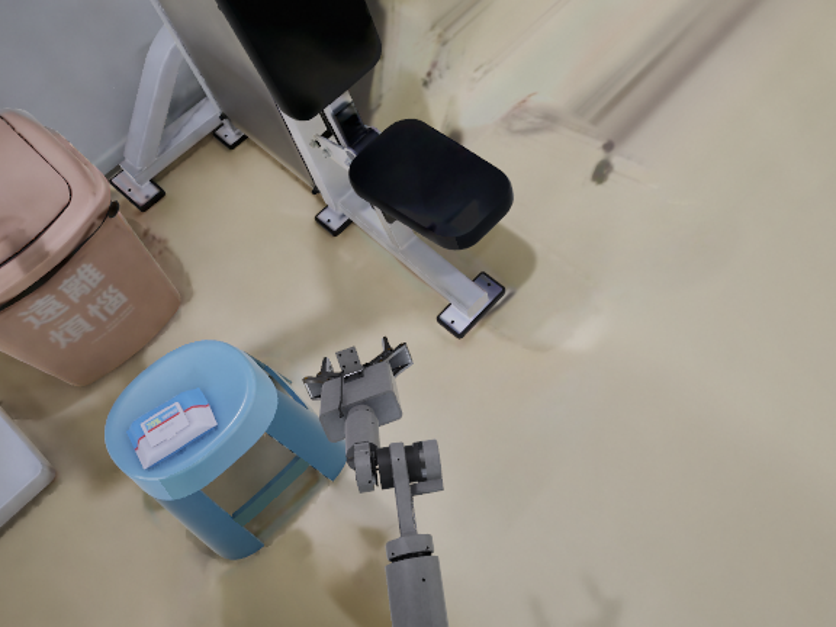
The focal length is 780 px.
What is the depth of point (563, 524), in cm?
195.8
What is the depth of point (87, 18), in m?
2.143
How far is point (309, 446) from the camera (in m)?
1.880
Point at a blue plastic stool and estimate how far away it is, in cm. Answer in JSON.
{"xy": [243, 418], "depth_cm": 164.8}
